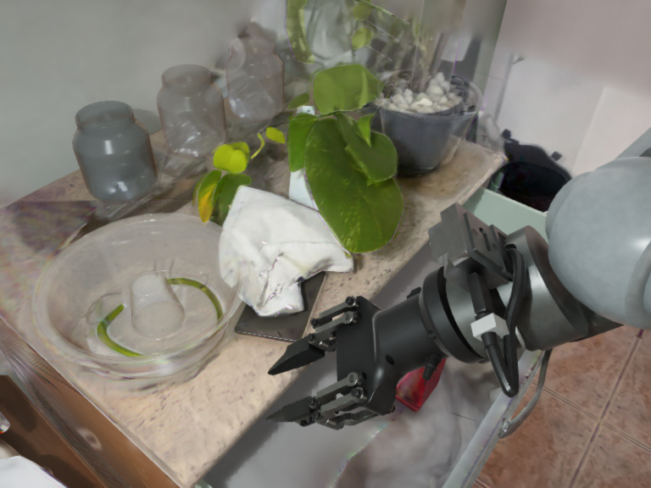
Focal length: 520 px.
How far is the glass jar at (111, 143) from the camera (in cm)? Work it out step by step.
Actual span ≈ 14.7 cm
Endpoints: (98, 102), (131, 201)
Span in the image = √((131 − 98)² + (201 − 102)²) = 104 px
Depth = focal length × actual span / span in the image = 520 × 14.7 / 104 = 73.5 cm
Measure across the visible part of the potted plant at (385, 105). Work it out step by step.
Actual span ≈ 24.1 cm
Endpoints: (343, 65), (446, 163)
Span in the image = √((446 − 343)² + (163 − 65)²) = 142 px
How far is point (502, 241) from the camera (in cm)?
32.2
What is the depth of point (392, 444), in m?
0.667
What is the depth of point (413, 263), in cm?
86.2
